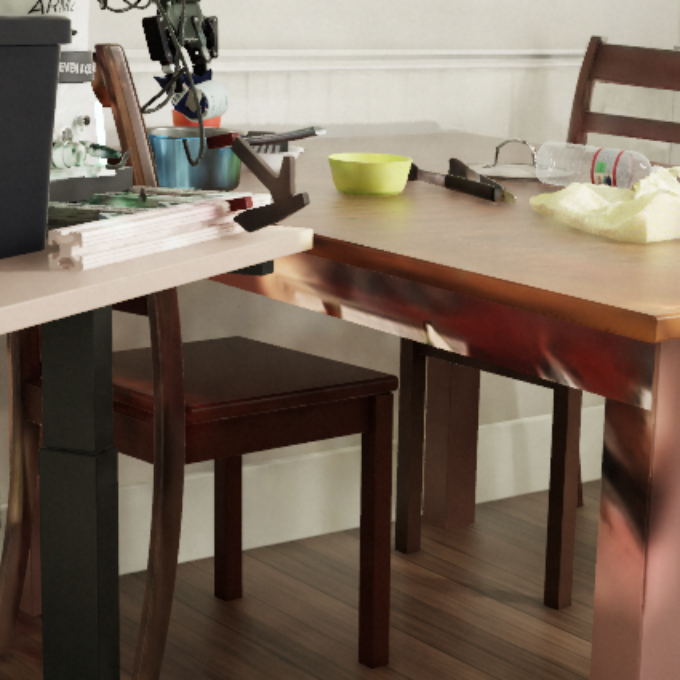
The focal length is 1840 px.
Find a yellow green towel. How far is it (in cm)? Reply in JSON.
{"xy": [629, 218], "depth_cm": 226.8}
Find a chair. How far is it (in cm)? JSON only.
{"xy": [602, 64], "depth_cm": 354.2}
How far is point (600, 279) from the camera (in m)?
2.012
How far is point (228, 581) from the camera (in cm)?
314.1
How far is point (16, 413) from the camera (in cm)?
281.8
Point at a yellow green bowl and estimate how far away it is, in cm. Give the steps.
Pixel: (344, 167)
Opposite edges: (331, 175), (407, 175)
Apparent size = 407 − 331 = 76 px
True size ≈ 10.8 cm
Depth = focal length × true size / apparent size = 1840 × 10.8 / 76 = 261.5 cm
